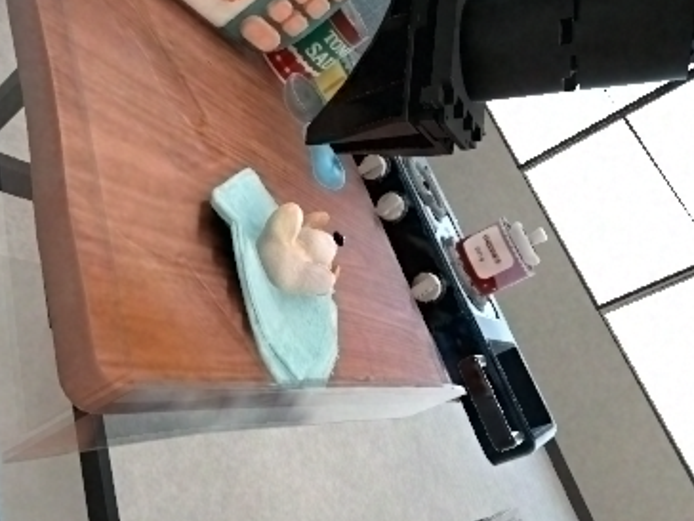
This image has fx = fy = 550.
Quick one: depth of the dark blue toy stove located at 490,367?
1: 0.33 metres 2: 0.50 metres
2
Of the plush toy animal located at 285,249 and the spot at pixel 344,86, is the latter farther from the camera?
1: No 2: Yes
2
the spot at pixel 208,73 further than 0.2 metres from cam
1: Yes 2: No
1
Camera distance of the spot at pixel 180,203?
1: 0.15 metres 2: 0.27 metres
2
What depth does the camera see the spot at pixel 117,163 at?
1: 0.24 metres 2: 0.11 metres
1
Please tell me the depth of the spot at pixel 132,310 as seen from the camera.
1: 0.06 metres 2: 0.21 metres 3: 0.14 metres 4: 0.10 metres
2
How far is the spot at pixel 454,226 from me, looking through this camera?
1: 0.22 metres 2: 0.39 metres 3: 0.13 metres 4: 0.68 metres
4
